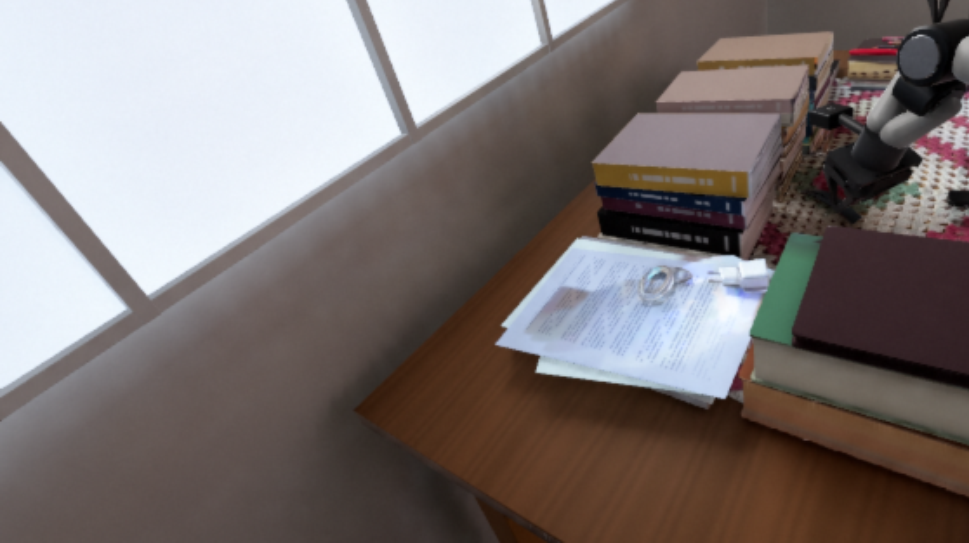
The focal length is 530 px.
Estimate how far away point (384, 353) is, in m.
0.836
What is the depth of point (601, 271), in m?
0.757
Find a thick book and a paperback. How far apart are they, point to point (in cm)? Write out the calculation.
Thick book: at (940, 417), depth ≈ 43.3 cm
Paperback: at (692, 144), depth ≈ 76.4 cm
Gap across the image ≈ 29.9 cm
Depth gap = 76.4 - 43.3 = 33.1 cm
Distance = √(gap across the image² + depth gap²) = √(29.9² + 33.1²) = 44.6 cm
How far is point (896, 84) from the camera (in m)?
0.635
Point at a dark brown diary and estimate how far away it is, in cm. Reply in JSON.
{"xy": [964, 325], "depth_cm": 42.5}
